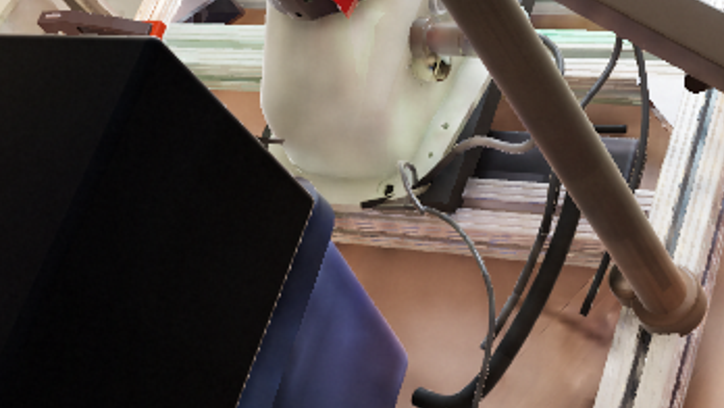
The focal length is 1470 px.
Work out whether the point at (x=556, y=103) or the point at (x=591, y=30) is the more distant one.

The point at (x=591, y=30)

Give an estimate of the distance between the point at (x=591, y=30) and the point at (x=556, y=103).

375mm

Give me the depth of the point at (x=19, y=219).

631mm

